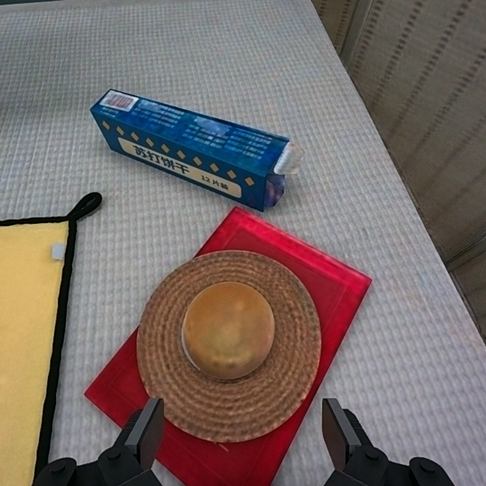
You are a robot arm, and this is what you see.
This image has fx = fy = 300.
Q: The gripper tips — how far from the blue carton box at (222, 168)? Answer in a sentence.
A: The distance from the fingertips to the blue carton box is 8.4 in.
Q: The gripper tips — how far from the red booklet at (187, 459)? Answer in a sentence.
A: The distance from the fingertips to the red booklet at (187, 459) is 3.7 in.
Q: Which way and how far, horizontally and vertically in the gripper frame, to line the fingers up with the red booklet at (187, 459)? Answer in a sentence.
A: Aligning the claw with the red booklet at (187, 459) in the gripper frame takes 1.6 in left and 2.7 in down.
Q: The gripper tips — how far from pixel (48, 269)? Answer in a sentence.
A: The distance from the fingertips to pixel (48, 269) is 9.5 in.
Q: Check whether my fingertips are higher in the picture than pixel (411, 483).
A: Yes.
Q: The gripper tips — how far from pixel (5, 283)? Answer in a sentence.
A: The distance from the fingertips to pixel (5, 283) is 10.4 in.
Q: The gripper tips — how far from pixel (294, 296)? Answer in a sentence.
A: The distance from the fingertips to pixel (294, 296) is 4.7 in.
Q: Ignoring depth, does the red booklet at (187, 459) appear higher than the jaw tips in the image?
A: No.
